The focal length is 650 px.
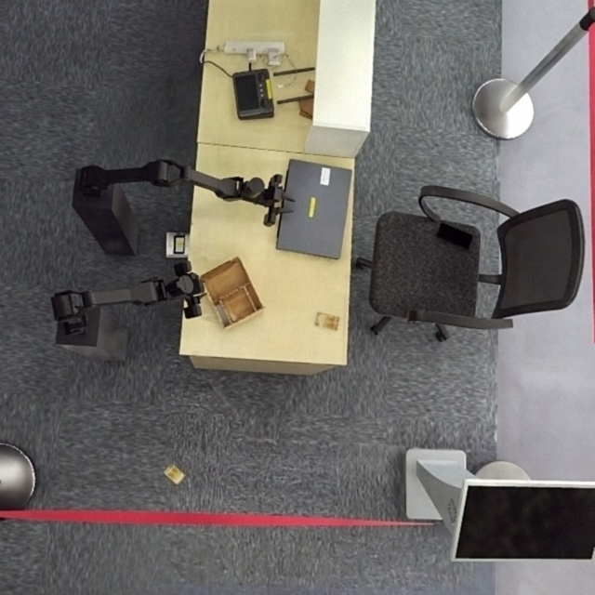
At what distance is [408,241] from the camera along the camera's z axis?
279.9cm

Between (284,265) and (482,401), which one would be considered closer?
(284,265)

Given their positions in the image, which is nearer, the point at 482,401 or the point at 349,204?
the point at 349,204

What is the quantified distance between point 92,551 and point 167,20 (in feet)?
8.440

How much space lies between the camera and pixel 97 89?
3.204 m

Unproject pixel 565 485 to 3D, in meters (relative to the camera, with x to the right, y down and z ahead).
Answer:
(0.872, 0.612, 2.119)

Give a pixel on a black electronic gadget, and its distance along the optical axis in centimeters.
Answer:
(253, 99), 246.4 centimeters

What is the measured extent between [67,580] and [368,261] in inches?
77.47

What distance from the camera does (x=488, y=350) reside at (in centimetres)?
324.8

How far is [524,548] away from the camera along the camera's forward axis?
217.4 centimetres

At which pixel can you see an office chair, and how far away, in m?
(535, 242), 2.530 m

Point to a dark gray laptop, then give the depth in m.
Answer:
(308, 229), 2.429 m

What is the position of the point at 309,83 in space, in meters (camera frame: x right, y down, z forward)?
(0.045, -0.839, 2.550)

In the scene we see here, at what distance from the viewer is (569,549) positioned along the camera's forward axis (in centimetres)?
219.3

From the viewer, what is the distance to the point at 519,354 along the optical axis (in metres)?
3.271

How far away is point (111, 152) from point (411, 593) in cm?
252.4

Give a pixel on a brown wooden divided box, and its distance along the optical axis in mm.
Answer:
(230,290), 2329 mm

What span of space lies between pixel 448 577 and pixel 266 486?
95.6cm

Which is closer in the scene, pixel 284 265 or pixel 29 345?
pixel 284 265

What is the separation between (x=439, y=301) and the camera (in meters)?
2.770

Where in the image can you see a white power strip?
(246, 47)

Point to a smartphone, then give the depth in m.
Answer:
(443, 234), 2.810 m

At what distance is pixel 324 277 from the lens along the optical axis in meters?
2.433
